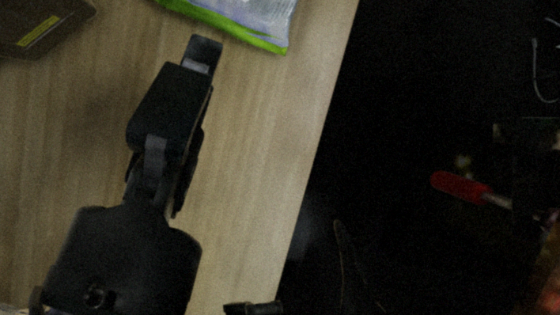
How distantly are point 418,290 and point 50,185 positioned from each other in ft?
4.207

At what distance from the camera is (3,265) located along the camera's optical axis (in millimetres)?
356

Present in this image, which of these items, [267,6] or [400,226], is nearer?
[267,6]

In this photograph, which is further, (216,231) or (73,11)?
(216,231)

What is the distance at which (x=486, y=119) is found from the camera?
121.0 centimetres

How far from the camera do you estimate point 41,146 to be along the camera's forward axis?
34.6 cm

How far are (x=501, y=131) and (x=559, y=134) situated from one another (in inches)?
2.23

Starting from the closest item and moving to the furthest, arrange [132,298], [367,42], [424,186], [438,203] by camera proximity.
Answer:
[132,298]
[438,203]
[424,186]
[367,42]

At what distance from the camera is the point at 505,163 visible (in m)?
1.004

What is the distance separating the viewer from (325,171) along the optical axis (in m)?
1.131

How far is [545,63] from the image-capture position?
121.5 centimetres

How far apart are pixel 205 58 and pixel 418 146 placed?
3.006ft

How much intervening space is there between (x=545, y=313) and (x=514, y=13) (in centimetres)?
115.6

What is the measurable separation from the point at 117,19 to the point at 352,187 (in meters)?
0.940

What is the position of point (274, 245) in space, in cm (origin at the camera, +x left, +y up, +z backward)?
(1.0, -11.2, -42.3)

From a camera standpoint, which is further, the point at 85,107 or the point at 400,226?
the point at 400,226

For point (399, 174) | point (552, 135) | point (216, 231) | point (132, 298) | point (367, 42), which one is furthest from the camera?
point (367, 42)

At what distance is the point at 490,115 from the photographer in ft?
3.971

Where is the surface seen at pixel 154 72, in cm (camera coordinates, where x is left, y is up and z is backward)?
(13.7, 9.1, -36.0)

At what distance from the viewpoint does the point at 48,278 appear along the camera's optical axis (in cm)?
14.7

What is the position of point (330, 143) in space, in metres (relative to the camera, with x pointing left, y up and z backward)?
(-0.152, 0.040, -1.118)

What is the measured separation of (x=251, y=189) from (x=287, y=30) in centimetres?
17.8

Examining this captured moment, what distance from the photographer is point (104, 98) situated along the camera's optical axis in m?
0.353
